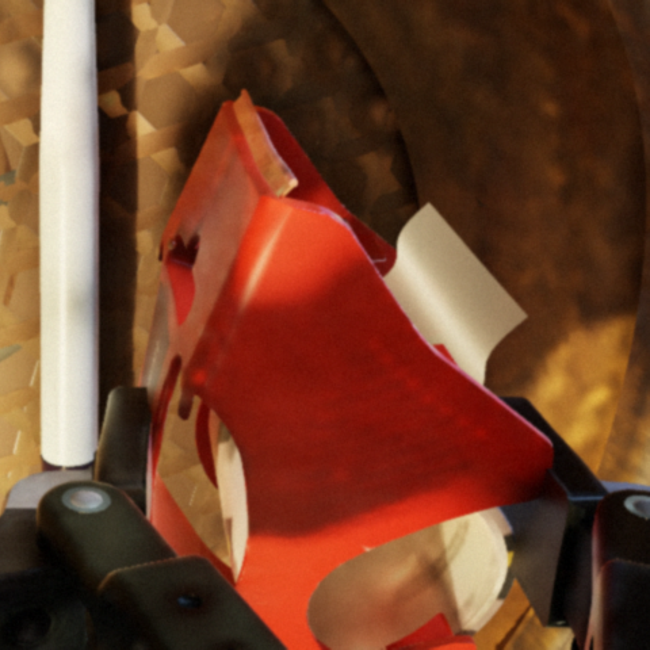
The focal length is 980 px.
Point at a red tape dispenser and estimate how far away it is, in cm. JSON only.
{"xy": [396, 415], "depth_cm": 13.4}
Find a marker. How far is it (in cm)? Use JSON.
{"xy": [65, 214], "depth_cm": 17.0}
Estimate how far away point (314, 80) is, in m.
0.193
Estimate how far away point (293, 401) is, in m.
0.132
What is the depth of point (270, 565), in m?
0.145
